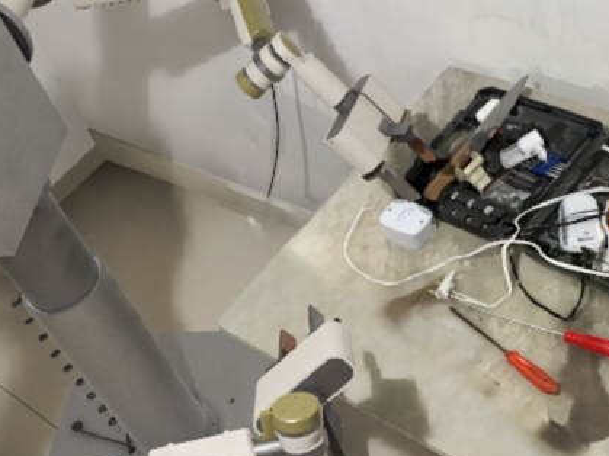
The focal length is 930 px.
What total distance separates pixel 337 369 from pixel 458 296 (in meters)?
0.488

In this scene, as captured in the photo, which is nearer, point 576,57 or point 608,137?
point 608,137

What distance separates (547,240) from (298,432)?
765 mm

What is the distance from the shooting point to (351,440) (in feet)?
7.759

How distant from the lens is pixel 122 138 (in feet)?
10.484

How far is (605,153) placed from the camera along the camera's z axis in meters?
1.639

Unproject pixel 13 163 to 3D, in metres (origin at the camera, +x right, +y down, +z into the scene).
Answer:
(-0.430, -0.095, 1.392)

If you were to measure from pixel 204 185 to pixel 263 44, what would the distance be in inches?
64.90

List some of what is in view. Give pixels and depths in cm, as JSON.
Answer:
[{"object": "white socket box", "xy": [417, 225], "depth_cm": 159.9}, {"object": "red screwdriver", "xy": [596, 342], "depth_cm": 138.4}]

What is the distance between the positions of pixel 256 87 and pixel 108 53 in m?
1.496

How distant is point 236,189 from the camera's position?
2959 mm

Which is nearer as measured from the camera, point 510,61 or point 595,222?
point 595,222

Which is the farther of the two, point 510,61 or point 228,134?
point 228,134

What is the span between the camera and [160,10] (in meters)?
2.473

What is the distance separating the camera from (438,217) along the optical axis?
1621 millimetres

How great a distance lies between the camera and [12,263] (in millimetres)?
1509

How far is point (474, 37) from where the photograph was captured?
1.866 meters

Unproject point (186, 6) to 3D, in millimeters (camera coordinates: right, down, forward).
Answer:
(-297, -558, 2388)
